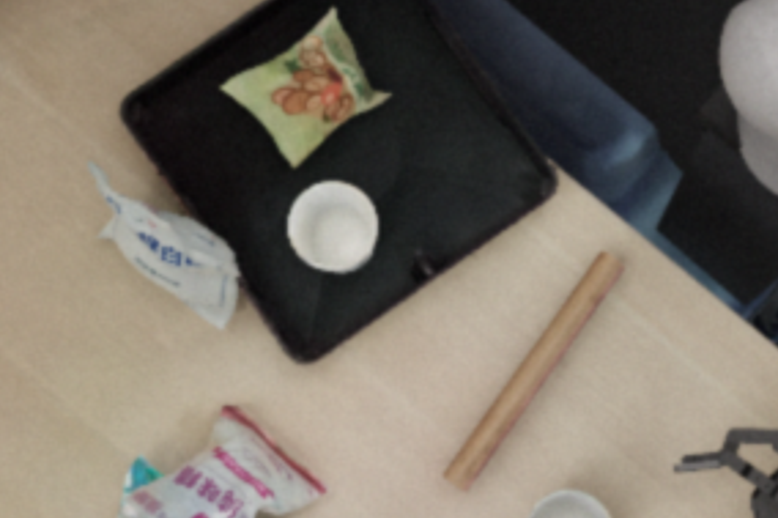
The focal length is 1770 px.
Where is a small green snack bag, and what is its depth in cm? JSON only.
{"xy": [286, 100], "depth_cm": 151.4}
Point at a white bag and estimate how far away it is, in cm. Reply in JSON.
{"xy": [179, 242], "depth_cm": 139.7}
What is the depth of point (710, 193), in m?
1.72
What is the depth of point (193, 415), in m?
1.54
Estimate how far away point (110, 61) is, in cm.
154.1
